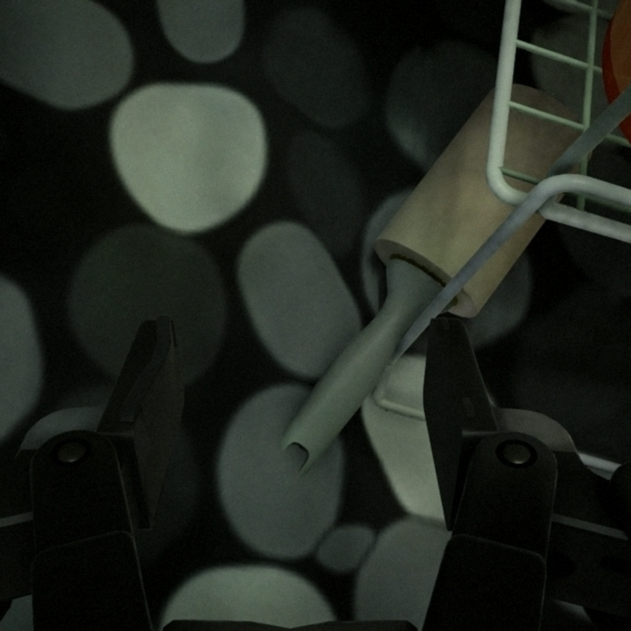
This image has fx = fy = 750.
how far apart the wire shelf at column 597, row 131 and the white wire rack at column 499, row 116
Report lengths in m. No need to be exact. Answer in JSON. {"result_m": 0.05}
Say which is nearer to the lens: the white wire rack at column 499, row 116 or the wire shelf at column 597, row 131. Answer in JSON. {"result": "wire shelf"}
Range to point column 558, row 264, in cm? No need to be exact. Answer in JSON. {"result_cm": 41}
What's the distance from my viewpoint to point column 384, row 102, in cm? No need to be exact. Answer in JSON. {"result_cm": 42}
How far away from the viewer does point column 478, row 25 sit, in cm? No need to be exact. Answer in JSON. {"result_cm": 45}
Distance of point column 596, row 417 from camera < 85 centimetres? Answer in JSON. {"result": true}
